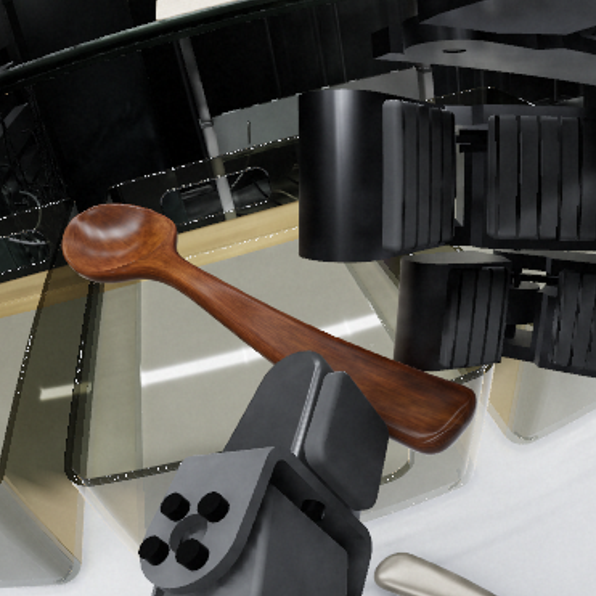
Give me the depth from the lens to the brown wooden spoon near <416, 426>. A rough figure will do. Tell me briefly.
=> 9 centimeters from the camera.
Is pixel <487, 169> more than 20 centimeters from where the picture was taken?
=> no
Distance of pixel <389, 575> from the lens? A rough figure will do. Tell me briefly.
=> Estimated at 19 centimeters.
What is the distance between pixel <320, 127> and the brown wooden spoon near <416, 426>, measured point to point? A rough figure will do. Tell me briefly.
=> Estimated: 6 centimeters.
